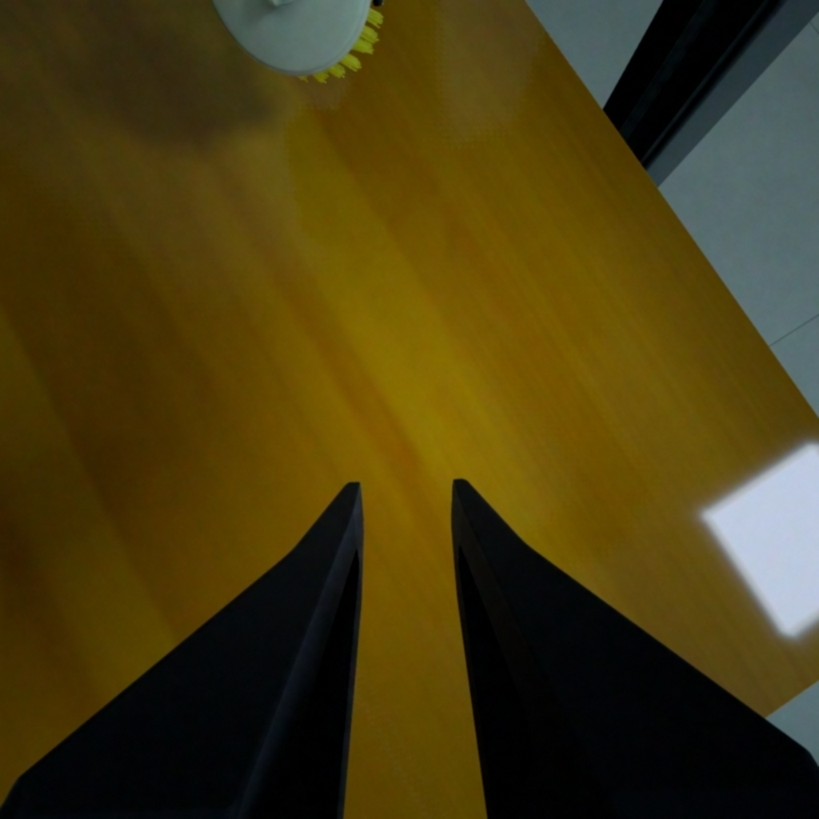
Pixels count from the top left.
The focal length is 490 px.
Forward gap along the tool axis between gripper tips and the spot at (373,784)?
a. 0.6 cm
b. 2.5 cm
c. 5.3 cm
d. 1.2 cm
b
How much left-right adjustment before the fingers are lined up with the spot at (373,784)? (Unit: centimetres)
left 1.7 cm
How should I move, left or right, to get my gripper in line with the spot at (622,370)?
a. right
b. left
a
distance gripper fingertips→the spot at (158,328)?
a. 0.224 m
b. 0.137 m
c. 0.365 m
a
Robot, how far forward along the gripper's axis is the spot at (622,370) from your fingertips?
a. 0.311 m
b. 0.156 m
b
